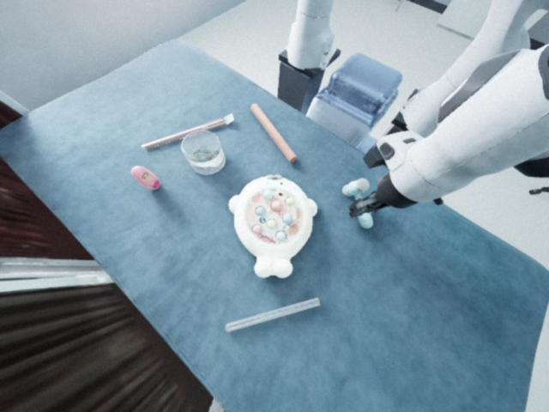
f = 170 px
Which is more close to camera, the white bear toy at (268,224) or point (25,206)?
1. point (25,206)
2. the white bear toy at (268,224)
2
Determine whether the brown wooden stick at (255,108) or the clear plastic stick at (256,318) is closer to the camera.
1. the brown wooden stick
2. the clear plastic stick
2
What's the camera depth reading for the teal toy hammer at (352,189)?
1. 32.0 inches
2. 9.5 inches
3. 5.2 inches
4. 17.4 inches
4
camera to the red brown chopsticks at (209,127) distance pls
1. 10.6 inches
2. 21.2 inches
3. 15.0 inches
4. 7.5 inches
2
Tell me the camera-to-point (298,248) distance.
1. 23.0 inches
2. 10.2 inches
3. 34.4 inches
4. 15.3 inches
4
